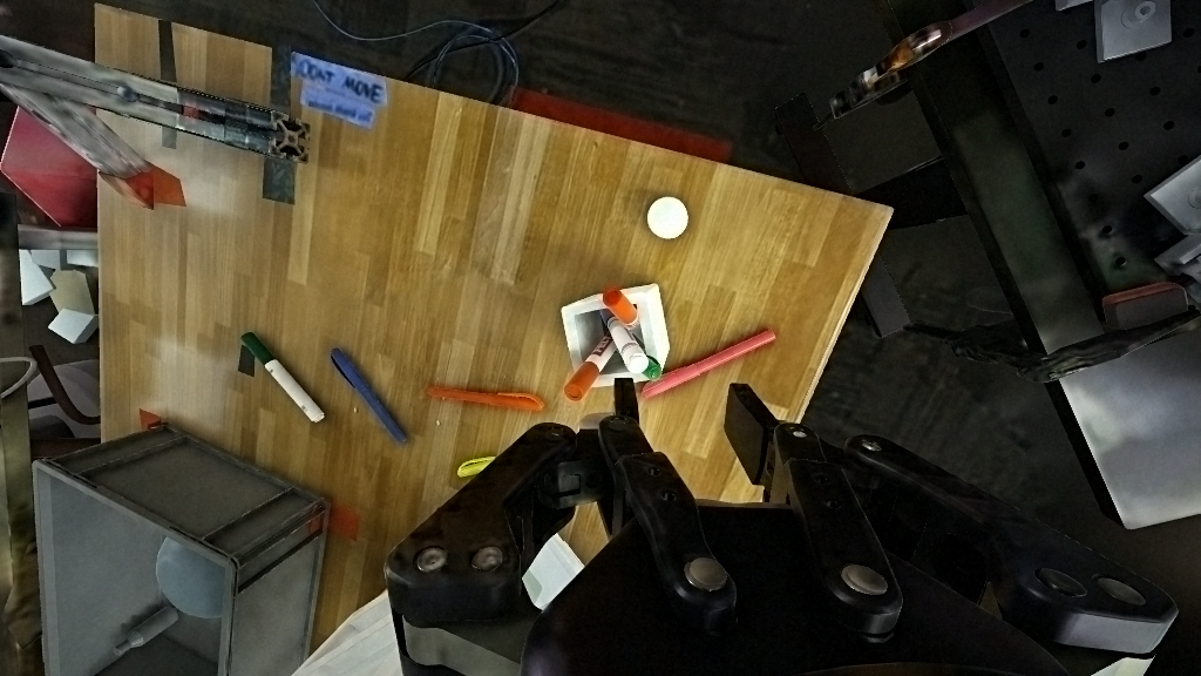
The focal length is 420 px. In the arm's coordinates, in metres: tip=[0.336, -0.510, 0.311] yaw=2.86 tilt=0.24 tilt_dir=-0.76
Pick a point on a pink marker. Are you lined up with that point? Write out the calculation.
Pink marker: at (755, 339)
Where the gripper would land: (691, 318)
Error right in the image ≈ 0.059 m
Error up in the image ≈ -0.014 m
Image right, in the arm's axes = (cos(yaw), sin(yaw)) = (cos(2.86), sin(2.86)) = (-0.961, 0.278)
Image up, in the arm's axes = (-sin(yaw), cos(yaw)) = (-0.278, -0.961)
Move = error right × image right + error up × image up = 0.059 × (-0.961, 0.278) + (-0.014) × (-0.278, -0.961) = (-0.053, 0.030) m
New position = tip + move = (0.336, -0.510) + (-0.053, 0.030) = (0.283, -0.480) m
Distance to move = √((-0.053)² + 0.030²) = 0.061 m
Lined up (within 0.02 m)? 0.061 ≥ 0.02, so no
